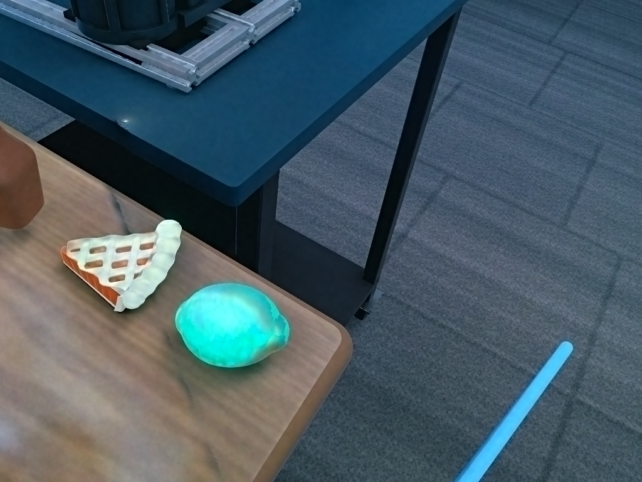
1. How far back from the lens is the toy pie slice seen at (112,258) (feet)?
1.1 feet.
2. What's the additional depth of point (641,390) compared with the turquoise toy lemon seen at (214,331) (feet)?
3.2 feet.
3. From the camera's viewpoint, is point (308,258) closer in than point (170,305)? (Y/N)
N.
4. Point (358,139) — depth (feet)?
5.7 feet.
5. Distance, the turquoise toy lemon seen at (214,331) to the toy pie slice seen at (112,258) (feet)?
0.3 feet.
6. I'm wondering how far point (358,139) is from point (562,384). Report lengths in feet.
2.9 feet.
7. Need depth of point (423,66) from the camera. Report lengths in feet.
2.7 feet.
